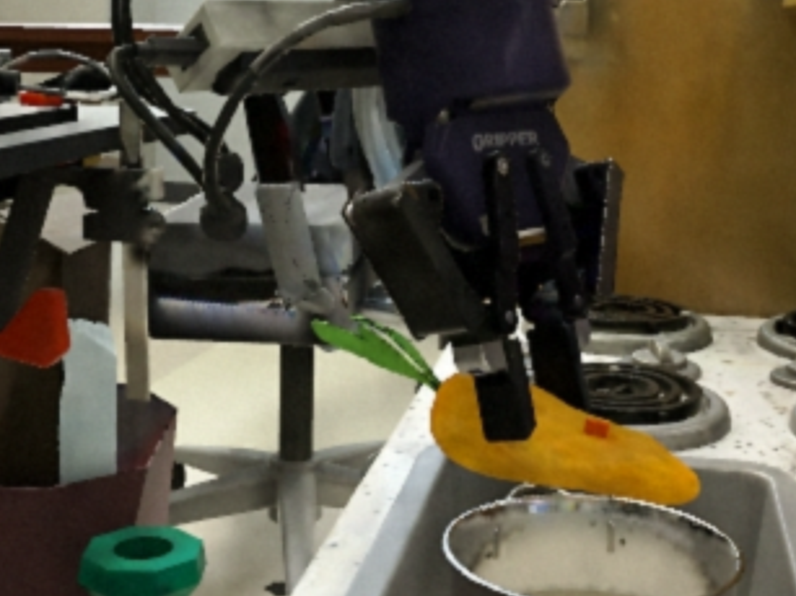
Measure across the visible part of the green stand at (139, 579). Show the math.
True size ≈ 13.0 cm
Edge pixels: (78, 579), (202, 579)
Apparent size = 202 - 78 = 124 px
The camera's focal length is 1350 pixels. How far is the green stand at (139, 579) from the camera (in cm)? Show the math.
Distance from the camera = focal length × true size / apparent size = 1350 × 13.0 / 124 = 141.5 cm
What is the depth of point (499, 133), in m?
0.521
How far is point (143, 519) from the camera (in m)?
1.588
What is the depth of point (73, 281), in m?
1.516
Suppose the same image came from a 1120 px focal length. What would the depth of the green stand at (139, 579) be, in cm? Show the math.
Distance from the camera = focal length × true size / apparent size = 1120 × 13.0 / 124 = 117.4 cm
